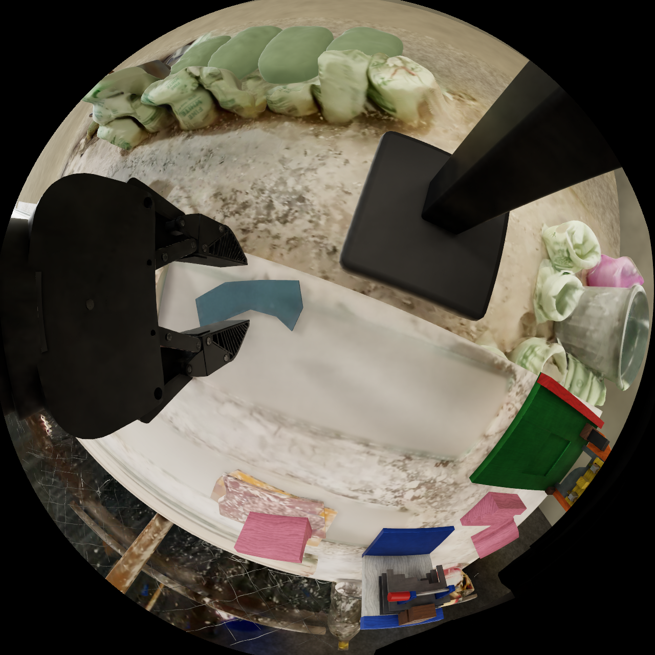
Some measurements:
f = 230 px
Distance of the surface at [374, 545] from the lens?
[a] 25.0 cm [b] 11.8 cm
a
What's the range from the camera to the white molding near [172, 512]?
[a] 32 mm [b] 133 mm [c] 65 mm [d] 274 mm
d
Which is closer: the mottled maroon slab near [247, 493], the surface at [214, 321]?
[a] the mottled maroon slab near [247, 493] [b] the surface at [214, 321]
b
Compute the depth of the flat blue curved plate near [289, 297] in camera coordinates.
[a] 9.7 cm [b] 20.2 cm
b
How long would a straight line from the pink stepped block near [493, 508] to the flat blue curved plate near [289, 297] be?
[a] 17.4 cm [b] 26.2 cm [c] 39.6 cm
c
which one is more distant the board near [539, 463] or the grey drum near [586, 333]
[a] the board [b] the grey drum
b
